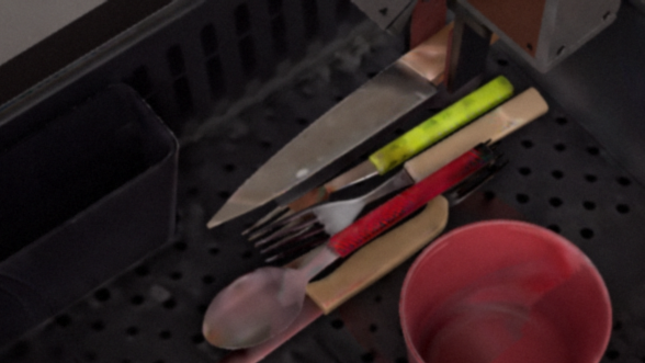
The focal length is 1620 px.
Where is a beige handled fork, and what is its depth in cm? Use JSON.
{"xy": [335, 215], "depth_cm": 91.6}
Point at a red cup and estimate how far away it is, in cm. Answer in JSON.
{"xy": [544, 333], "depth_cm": 87.2}
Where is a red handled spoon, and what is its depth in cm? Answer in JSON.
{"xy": [273, 309], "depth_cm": 88.6}
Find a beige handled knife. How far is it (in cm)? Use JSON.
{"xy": [408, 236], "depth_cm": 89.6}
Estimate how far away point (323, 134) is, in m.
0.769
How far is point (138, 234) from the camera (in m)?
0.886
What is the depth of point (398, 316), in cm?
88.7
